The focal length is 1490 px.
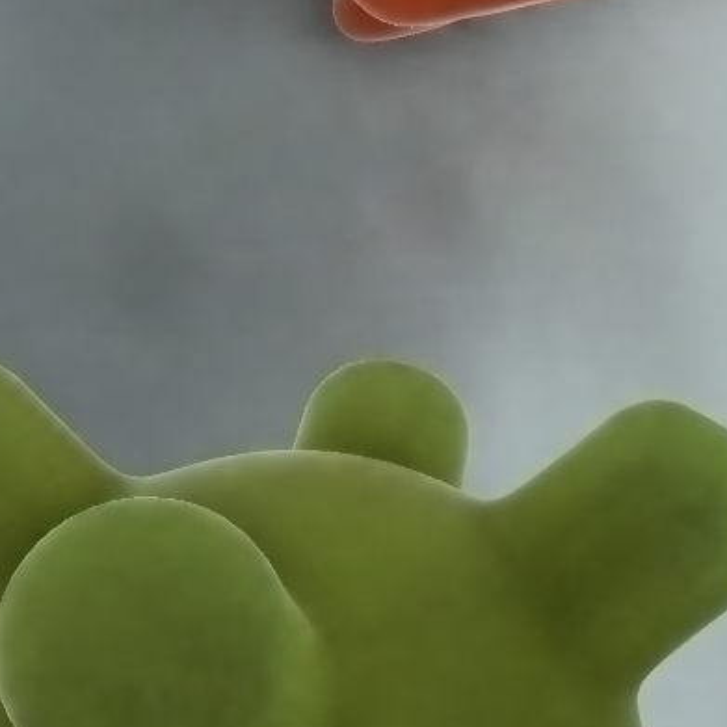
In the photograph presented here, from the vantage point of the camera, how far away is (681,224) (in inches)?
9.37

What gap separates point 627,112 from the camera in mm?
234

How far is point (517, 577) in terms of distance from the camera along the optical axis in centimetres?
9.2

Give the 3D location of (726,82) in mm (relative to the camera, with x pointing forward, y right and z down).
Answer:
(233, 57, -44)

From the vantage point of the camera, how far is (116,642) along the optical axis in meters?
0.068

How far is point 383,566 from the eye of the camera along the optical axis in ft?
0.291

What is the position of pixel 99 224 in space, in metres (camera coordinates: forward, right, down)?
(0.238, -0.041, -0.022)

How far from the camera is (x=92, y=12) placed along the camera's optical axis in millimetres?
231

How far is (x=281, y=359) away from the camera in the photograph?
24.2 cm

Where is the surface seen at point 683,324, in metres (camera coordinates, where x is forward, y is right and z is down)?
(0.241, 0.052, -0.006)

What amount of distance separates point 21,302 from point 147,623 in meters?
0.179

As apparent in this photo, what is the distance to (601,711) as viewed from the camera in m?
0.091

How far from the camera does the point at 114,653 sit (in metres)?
0.068
